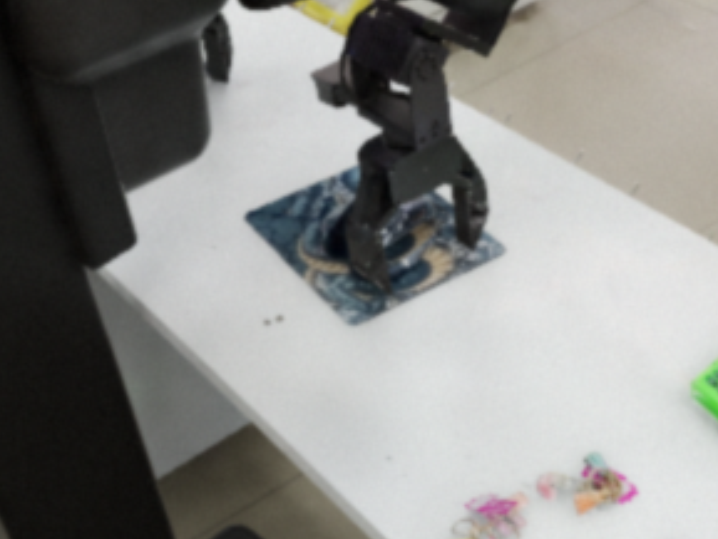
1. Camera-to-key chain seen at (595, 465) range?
approximately 103.7 centimetres
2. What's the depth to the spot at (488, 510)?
approximately 101.2 centimetres
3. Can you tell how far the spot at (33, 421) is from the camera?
approximately 120.1 centimetres
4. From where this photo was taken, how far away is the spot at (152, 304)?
approximately 128.0 centimetres
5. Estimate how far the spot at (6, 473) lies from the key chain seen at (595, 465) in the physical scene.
approximately 56.7 centimetres
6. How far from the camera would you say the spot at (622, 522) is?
approximately 100.6 centimetres
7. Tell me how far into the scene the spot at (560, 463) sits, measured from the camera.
approximately 106.1 centimetres
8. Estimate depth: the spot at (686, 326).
approximately 117.2 centimetres
